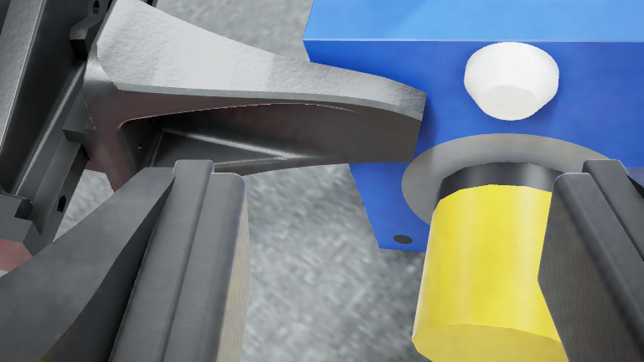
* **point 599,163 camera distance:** 12.0 cm
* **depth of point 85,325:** 7.8 cm
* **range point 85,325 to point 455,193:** 12.9 cm
